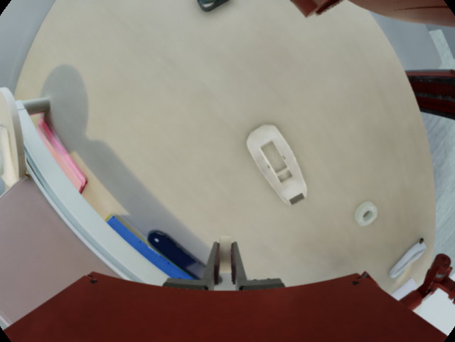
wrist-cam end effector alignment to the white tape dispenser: 69 mm right / 98 mm up.
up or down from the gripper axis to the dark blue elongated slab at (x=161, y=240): Down.
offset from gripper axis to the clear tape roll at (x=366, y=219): 282 mm right / 10 mm down.
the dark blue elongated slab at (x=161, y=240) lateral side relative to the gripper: Left.
